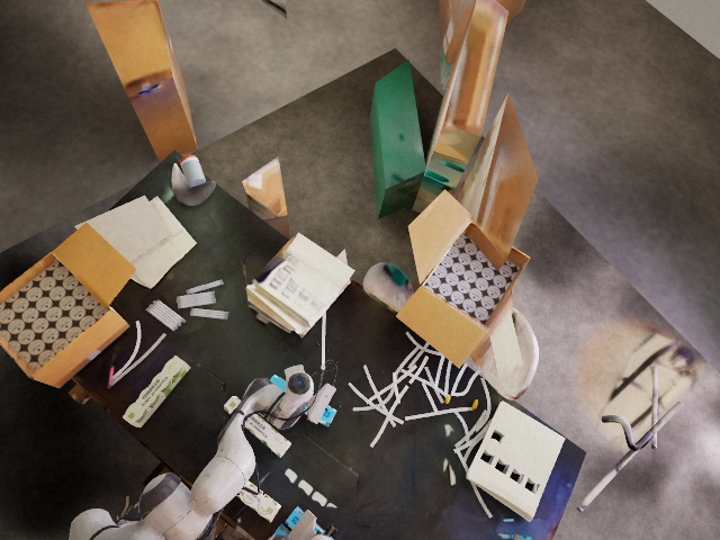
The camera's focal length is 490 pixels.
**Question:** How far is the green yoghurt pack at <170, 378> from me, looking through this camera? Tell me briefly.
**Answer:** The camera is 5.8 feet from the green yoghurt pack at <170, 378>.

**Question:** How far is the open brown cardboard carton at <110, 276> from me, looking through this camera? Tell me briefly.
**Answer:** The camera is 5.9 feet from the open brown cardboard carton at <110, 276>.

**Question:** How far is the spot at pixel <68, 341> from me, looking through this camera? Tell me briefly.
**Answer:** The camera is 5.7 feet from the spot at pixel <68, 341>.

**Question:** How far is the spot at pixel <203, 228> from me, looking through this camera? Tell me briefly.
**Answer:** The camera is 7.0 feet from the spot at pixel <203, 228>.

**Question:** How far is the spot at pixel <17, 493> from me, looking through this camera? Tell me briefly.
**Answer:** The camera is 7.7 feet from the spot at pixel <17, 493>.

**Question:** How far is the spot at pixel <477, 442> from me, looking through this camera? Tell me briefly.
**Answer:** The camera is 6.2 feet from the spot at pixel <477, 442>.

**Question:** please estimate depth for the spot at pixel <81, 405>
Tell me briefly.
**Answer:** The depth is 8.3 feet.

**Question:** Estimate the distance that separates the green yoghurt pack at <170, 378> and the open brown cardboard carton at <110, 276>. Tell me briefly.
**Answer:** Looks like 1.4 feet.

